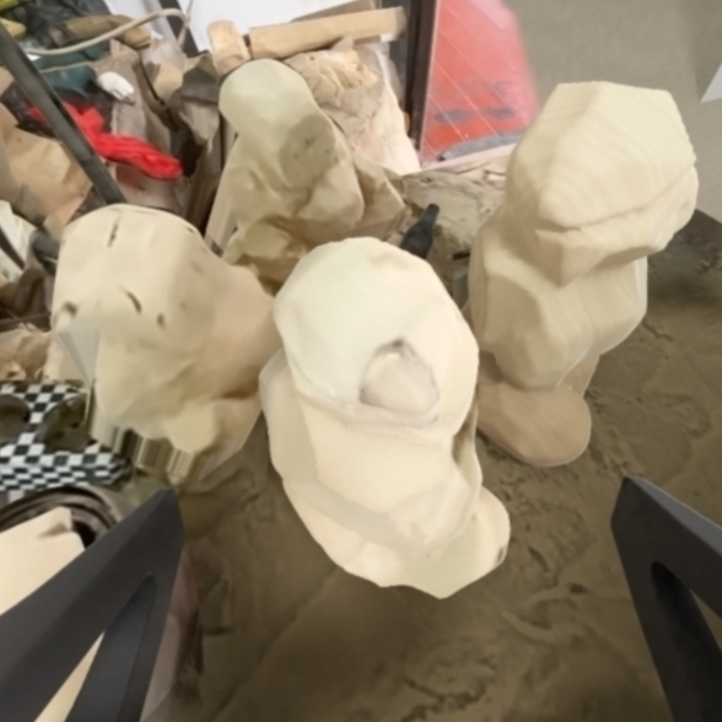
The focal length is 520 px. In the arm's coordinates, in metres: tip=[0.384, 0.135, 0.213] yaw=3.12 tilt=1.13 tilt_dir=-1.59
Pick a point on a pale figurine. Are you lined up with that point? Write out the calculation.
Pale figurine: at (368, 307)
Going straight down, the gripper lands at: (379, 614)
Error right in the picture ≈ -0.006 m
Error up in the picture ≈ 0.049 m
Picture right, in the arm's axes = (cos(yaw), sin(yaw)) = (cos(3.12), sin(3.12)) = (-1.000, 0.022)
Picture up, in the arm's axes = (-sin(yaw), cos(yaw)) = (-0.022, -1.000)
Move = error right · picture right + error up · picture up = -0.006 · (-1.000, 0.022) + 0.049 · (-0.022, -1.000) = (0.005, -0.049) m
New position = tip + move = (0.384, 0.135) + (0.005, -0.049) = (0.389, 0.086) m
Length of the move = √(0.005² + (-0.049)²) = 0.049 m
Lined up (within 0.02 m)? 0.049 ≥ 0.02, so no
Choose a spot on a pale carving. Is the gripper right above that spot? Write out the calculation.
Pale carving: at (154, 283)
Going straight down, the gripper lands at: (379, 614)
Error right in the picture ≈ -0.103 m
Error up in the picture ≈ 0.119 m
Picture right, in the arm's axes = (cos(yaw), sin(yaw)) = (cos(3.12), sin(3.12)) = (-1.000, 0.022)
Picture up, in the arm's axes = (-sin(yaw), cos(yaw)) = (-0.022, -1.000)
Move = error right · picture right + error up · picture up = -0.103 · (-1.000, 0.022) + 0.119 · (-0.022, -1.000) = (0.100, -0.121) m
New position = tip + move = (0.384, 0.135) + (0.100, -0.121) = (0.484, 0.014) m
Length of the move = √(0.100² + (-0.121)²) = 0.157 m
Lined up (within 0.02 m)? 0.157 ≥ 0.02, so no
